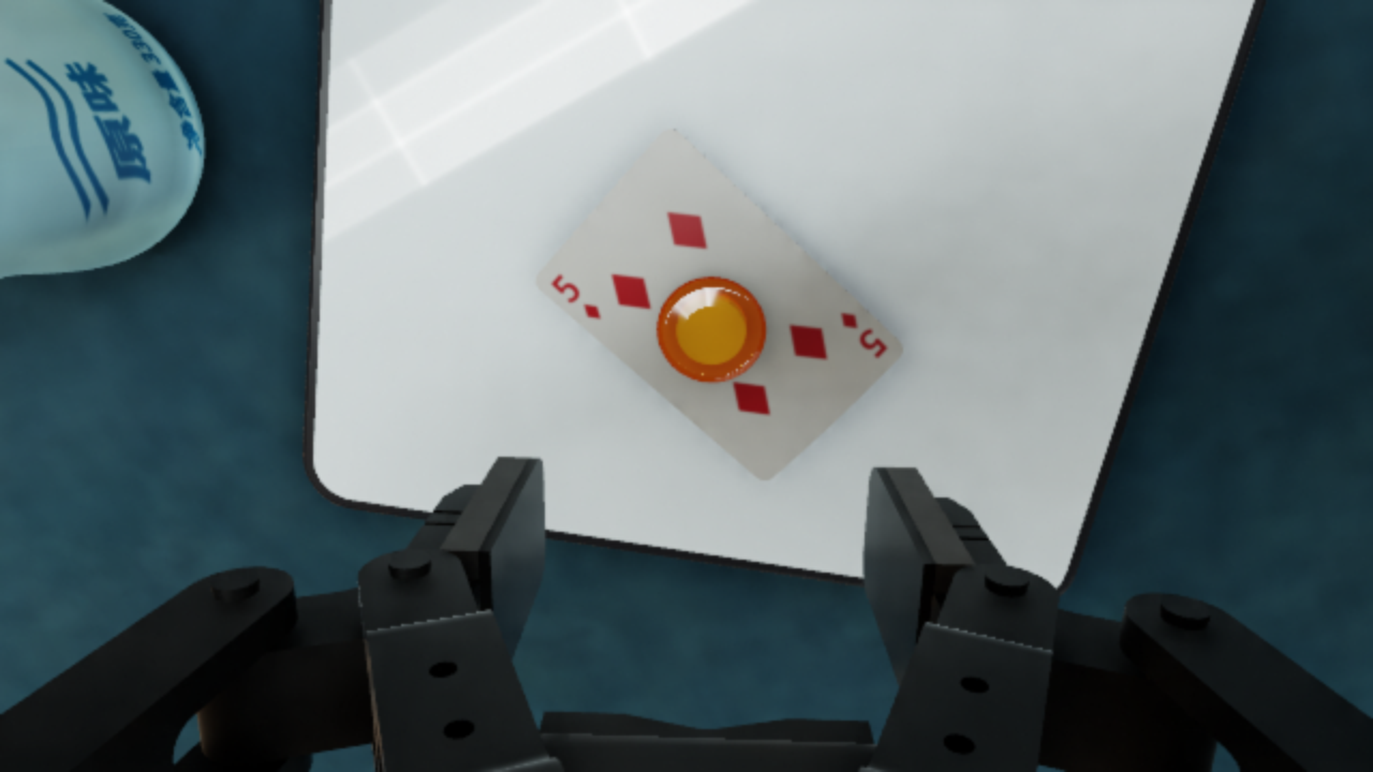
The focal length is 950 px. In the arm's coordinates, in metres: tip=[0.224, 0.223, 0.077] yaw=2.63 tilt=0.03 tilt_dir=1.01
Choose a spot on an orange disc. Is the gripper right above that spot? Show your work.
Orange disc: at (713, 322)
Spot straight below the gripper: (706, 357)
Offset right in the picture ≈ 0.001 m
Offset up in the picture ≈ 0.010 m
Picture right, in the arm's axes = (cos(yaw), sin(yaw)) = (cos(2.63), sin(2.63)) = (-0.872, 0.490)
Picture up, in the arm's axes = (-sin(yaw), cos(yaw)) = (-0.490, -0.872)
Move = offset right × picture right + offset up × picture up = 0.001 × (-0.872, 0.490) + 0.010 × (-0.490, -0.872) = (-0.006, -0.008) m
New position = tip + move = (0.224, 0.223) + (-0.006, -0.008) = (0.218, 0.215) m
Length of the move = √((-0.006)² + (-0.008)²) = 0.010 m
Lined up (within 0.02 m)? 0.010 < 0.02, so yes
